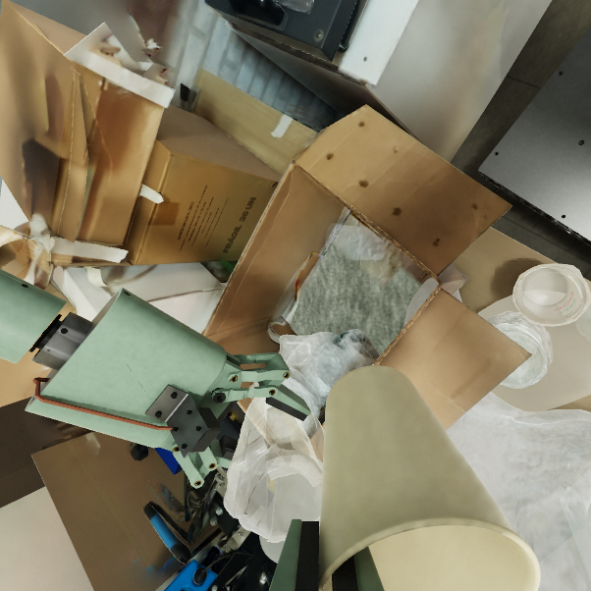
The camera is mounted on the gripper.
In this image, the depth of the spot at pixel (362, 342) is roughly 65 centimetres.
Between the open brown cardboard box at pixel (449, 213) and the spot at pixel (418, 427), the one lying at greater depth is the open brown cardboard box at pixel (449, 213).
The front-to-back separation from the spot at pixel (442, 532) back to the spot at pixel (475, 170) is 107 centimetres.
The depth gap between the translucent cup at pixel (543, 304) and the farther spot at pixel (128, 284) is 18 centimetres.
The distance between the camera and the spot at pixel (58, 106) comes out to 43 centimetres.
